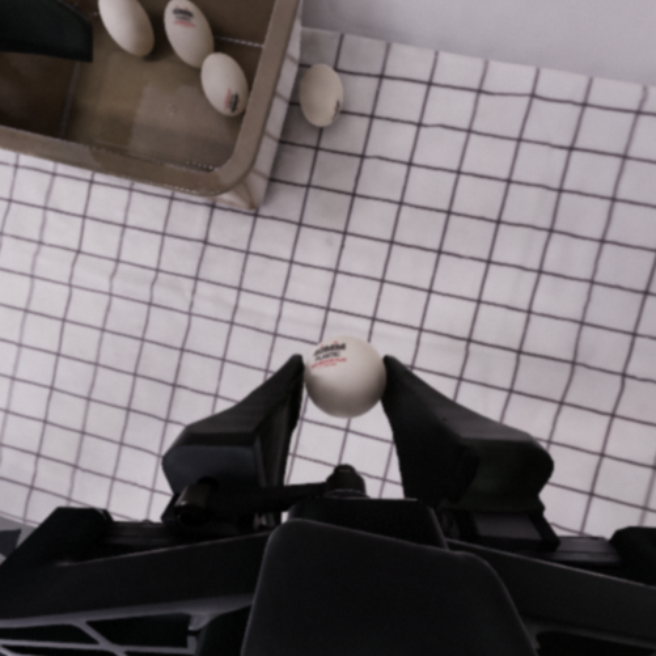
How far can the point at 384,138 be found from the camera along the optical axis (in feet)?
0.757

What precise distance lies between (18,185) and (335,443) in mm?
455

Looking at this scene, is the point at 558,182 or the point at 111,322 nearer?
the point at 558,182

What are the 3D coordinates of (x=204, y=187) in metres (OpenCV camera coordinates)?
(-0.080, -0.091, 0.149)

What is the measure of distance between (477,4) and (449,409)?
1.096 feet

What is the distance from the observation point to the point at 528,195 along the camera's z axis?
0.222 metres

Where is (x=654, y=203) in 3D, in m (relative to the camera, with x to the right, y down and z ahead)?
(0.300, -0.114, 0.216)

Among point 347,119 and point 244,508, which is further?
point 347,119

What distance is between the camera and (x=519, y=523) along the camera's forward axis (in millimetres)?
53

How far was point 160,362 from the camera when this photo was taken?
0.805 ft

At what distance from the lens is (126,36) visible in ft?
0.717

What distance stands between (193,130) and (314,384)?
303mm

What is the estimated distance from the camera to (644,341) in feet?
0.708

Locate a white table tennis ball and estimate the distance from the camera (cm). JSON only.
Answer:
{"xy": [335, 372], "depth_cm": 9.4}

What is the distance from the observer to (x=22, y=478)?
256 mm

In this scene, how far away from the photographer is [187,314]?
0.243 metres

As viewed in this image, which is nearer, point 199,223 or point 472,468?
point 472,468

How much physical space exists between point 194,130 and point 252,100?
0.145m
